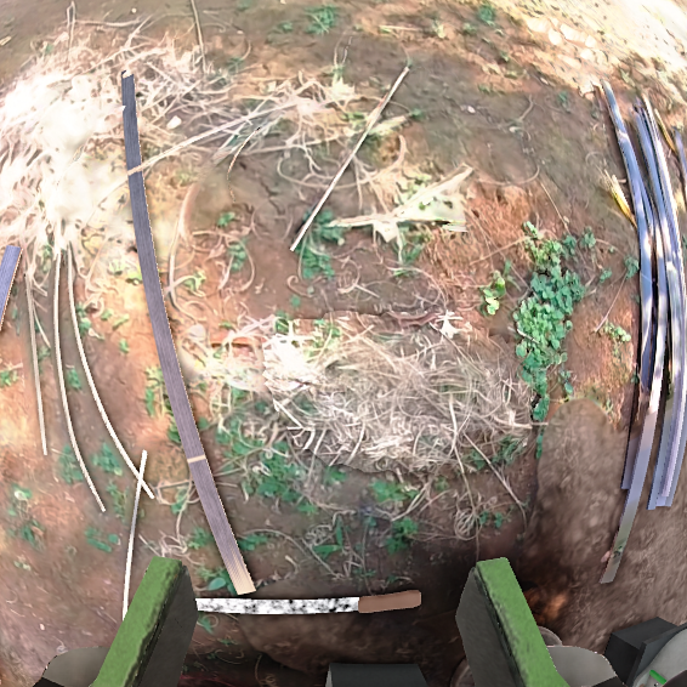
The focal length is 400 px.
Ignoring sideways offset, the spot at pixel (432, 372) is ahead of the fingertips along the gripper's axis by 40.6 centimeters.
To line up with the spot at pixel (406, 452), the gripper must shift right.
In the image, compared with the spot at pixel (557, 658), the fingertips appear higher.
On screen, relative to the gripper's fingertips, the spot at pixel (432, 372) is higher.
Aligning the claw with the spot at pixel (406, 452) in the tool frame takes 10.1 centimeters to the right and 19.7 centimeters down.
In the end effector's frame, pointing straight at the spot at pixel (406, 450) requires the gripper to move down.
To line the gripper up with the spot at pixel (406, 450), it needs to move 10.1 centimeters to the right.
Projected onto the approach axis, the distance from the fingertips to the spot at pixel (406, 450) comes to 38.0 centimeters.
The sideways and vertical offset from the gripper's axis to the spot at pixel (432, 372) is 13.4 centimeters to the right and 9.6 centimeters down.
